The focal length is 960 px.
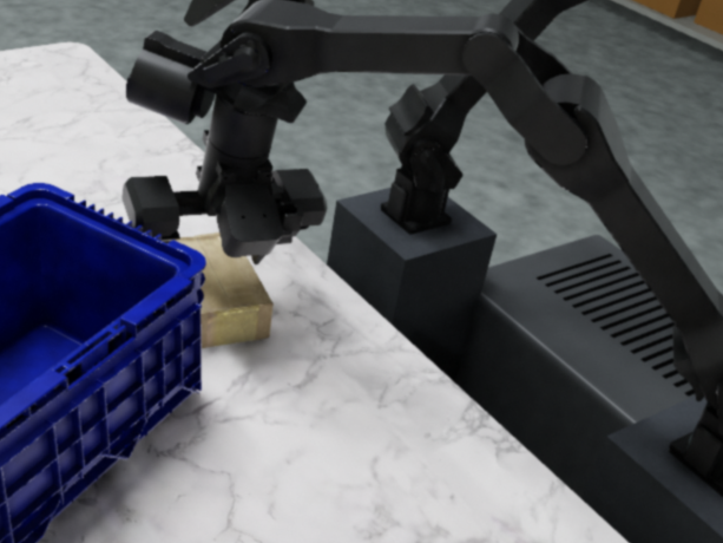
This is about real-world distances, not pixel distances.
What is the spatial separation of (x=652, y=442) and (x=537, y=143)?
1.099 ft

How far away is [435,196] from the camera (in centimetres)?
113.1

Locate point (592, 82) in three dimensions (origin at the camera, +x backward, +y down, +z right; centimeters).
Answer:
(-76.8, -14.9, 18.1)

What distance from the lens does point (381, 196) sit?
1.204m

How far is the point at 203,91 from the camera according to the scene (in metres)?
0.807

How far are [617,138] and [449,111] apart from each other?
32.9 cm

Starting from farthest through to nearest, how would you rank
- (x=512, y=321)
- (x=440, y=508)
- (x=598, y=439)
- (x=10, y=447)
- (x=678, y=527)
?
(x=512, y=321), (x=598, y=439), (x=678, y=527), (x=440, y=508), (x=10, y=447)

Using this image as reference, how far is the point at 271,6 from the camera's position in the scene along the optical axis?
0.777 metres

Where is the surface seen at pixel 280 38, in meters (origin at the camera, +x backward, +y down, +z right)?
(-0.749, -0.183, -0.064)

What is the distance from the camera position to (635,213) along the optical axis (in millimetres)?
769

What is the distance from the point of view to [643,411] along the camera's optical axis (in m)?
1.079

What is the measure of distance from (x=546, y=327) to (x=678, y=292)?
1.274 feet

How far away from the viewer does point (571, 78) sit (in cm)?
76.3

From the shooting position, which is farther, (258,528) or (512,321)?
(512,321)

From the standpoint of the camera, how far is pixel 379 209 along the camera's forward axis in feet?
3.863

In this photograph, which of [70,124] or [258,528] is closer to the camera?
[258,528]

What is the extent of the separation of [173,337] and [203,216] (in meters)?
0.368

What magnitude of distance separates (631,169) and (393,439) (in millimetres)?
304

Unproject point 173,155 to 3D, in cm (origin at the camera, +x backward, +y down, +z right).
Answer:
(-121.1, -14.9, -24.0)

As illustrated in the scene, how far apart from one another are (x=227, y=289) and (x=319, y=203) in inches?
4.82

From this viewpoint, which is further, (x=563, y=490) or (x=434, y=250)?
(x=434, y=250)

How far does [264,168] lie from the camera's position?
2.764 ft

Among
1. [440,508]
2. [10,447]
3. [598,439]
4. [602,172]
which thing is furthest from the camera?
[598,439]
